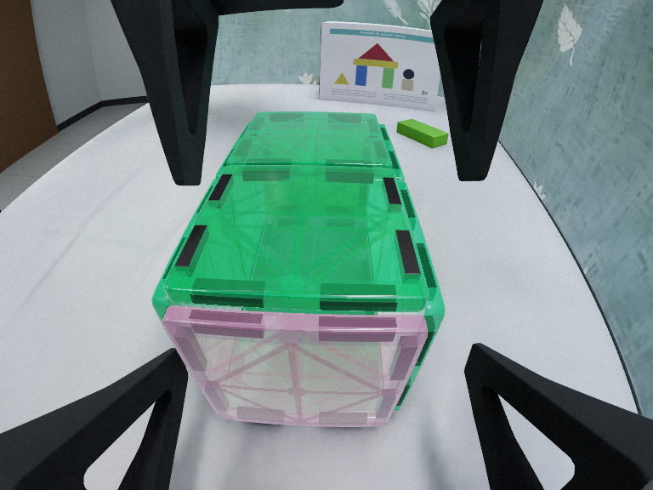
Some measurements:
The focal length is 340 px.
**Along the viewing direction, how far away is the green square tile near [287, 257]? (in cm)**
About 9.7 centimetres.

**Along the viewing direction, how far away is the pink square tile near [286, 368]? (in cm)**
About 9.8 centimetres.

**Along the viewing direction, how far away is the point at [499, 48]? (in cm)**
About 7.0 centimetres.

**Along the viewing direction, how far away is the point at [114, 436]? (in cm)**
About 6.0 centimetres.

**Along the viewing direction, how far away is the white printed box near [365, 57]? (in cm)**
About 45.2 centimetres.

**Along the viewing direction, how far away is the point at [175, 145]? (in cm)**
About 8.1 centimetres.

